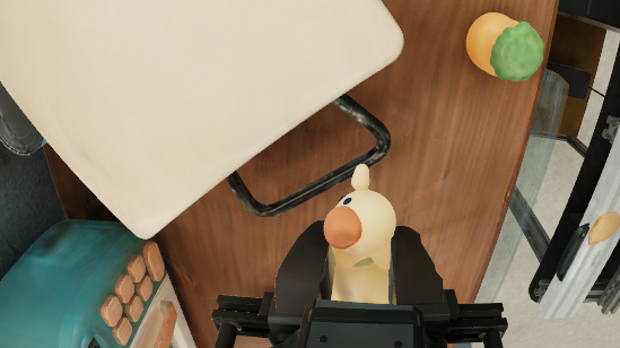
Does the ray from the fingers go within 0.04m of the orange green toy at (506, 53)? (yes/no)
no
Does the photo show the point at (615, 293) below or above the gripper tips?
below
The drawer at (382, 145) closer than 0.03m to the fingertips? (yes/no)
no
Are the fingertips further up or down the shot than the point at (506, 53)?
down
